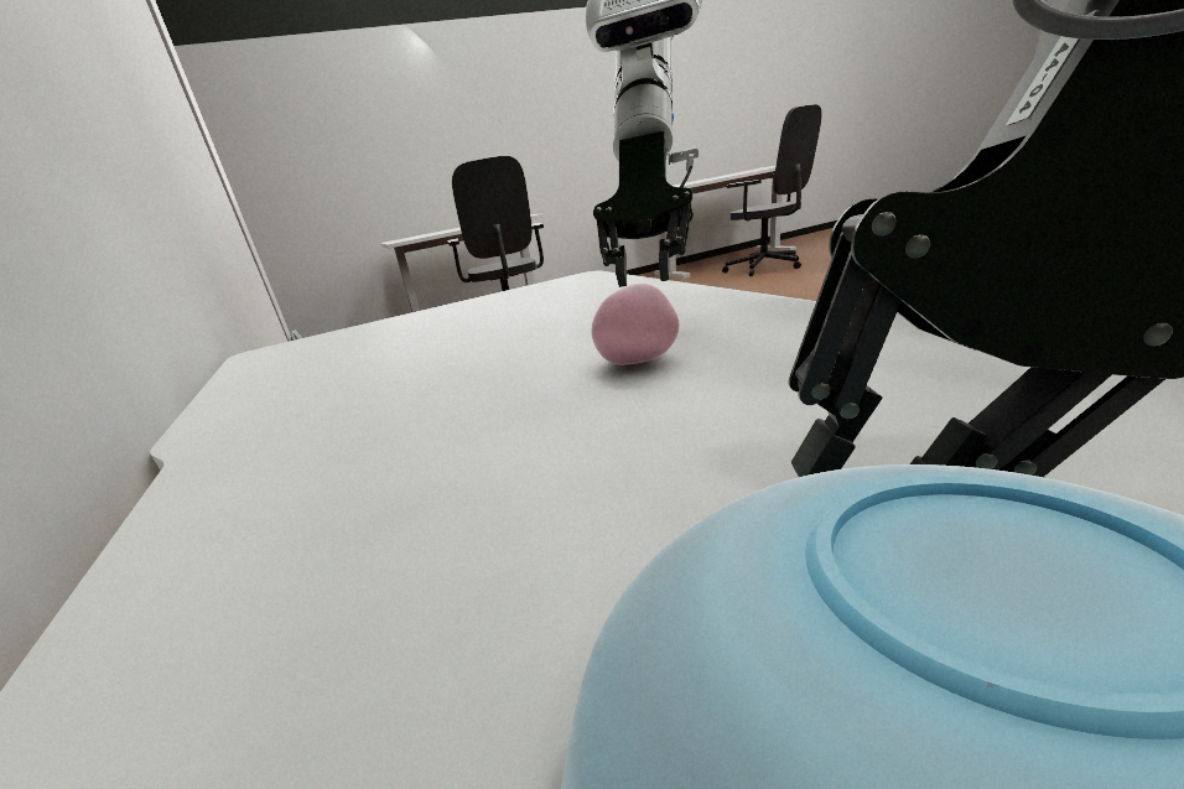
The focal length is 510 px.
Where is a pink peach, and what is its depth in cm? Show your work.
Pixel: (617, 337)
Edge pixels: (594, 345), (672, 306)
Size in the image = √((672 - 594)² + (345 - 306)²) = 87 px
Real size ≈ 6.4 cm
Depth = focal length · real size / size in the image = 510 · 6.4 / 87 = 37.5 cm
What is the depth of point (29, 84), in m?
0.435
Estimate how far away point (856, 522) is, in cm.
8.8
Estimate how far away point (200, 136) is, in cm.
109.7
